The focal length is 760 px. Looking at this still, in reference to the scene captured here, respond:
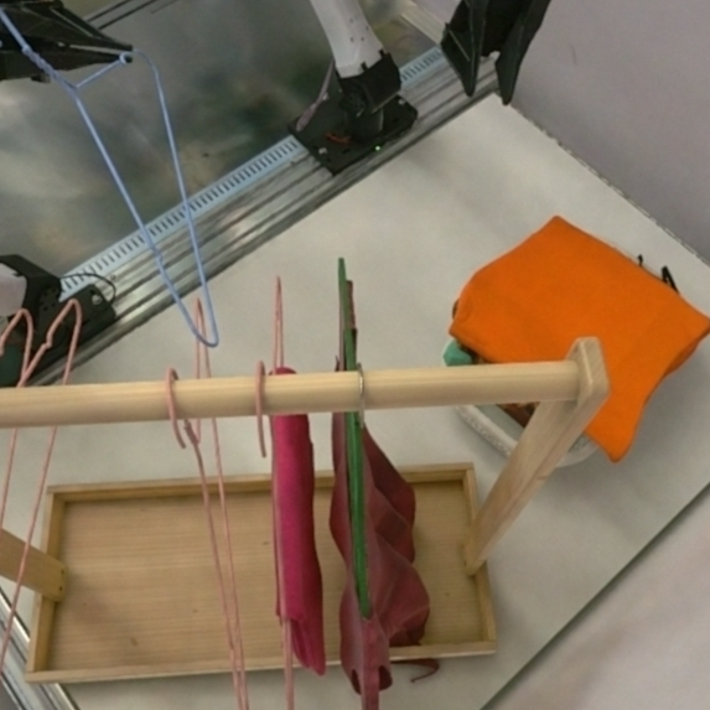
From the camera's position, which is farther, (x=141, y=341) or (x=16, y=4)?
(x=141, y=341)

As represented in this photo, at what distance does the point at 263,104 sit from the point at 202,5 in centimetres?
27.8

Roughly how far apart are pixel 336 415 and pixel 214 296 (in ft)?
1.49

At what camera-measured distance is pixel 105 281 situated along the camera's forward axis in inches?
44.44

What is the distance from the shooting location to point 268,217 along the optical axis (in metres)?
1.24

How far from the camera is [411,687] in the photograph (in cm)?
91.6

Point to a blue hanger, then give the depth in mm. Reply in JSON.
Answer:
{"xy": [188, 320], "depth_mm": 549}

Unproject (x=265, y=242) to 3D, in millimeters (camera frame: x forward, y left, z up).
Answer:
(1241, 145, 183)

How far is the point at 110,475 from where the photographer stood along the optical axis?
1040 mm

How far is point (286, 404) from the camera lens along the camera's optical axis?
47.3cm

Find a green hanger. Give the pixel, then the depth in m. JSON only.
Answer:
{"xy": [358, 506], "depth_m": 0.544}

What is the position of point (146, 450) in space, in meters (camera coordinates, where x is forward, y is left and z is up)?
(1.056, 0.290, -0.133)

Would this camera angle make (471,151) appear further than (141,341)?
Yes

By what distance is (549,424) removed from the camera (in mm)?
550

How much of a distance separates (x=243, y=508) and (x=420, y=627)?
27.9 centimetres

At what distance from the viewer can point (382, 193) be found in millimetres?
1265

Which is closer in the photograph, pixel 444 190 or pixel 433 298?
pixel 433 298

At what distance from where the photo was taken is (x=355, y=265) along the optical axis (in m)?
1.20

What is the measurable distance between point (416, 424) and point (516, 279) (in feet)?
0.80
